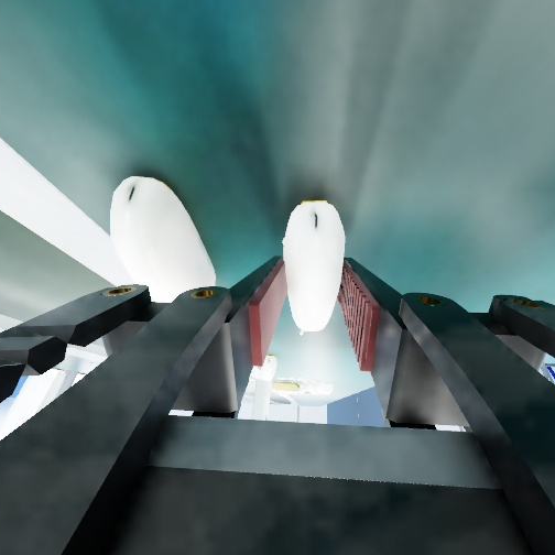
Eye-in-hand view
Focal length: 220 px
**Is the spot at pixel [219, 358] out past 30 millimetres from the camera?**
Yes

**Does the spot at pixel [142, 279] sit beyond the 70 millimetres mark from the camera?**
Yes

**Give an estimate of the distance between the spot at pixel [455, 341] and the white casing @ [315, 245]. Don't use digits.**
Sixty-seven millimetres

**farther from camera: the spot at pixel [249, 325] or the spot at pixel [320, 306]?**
The spot at pixel [320, 306]

